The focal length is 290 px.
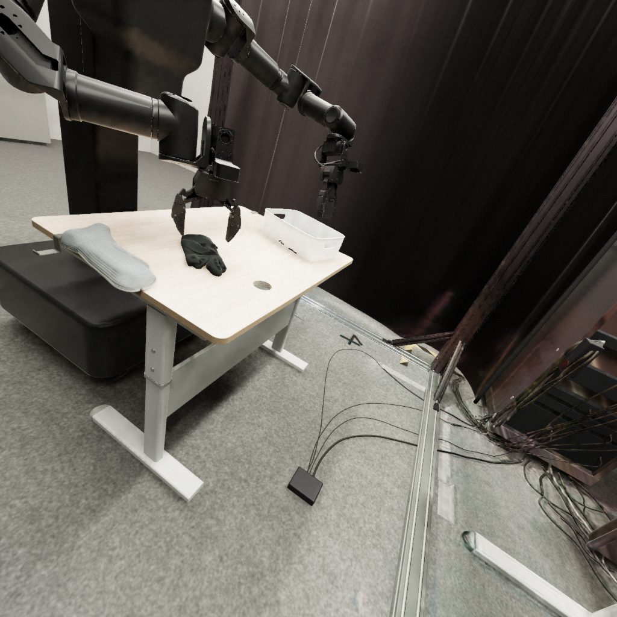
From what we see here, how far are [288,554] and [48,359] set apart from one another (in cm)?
108.9

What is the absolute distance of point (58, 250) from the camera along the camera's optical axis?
656mm

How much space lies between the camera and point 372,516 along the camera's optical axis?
96.2cm

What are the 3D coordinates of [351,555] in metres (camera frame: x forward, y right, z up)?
(0.851, 0.128, -0.734)

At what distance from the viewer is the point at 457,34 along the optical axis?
1591mm

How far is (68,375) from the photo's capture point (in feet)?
3.459

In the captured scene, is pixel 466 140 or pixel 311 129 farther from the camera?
pixel 311 129

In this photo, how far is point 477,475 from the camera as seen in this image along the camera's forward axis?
1.240m

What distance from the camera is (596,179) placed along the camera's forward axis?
132.3 cm

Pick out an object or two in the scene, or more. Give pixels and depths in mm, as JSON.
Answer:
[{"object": "white plastic basket", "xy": [326, 236], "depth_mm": 1131}, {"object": "grey mitten", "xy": [81, 240], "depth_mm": 601}]

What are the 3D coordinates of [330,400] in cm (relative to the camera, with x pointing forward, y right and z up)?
(134.4, 10.3, -43.4)

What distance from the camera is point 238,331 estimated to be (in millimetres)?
563

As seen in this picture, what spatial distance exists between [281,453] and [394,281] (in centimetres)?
145.0

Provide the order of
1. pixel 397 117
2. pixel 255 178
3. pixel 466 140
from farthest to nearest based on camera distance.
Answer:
1. pixel 255 178
2. pixel 397 117
3. pixel 466 140

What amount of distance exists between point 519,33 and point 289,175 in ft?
4.887

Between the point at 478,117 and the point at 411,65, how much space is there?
1.665 ft

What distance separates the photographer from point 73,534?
2.326 feet
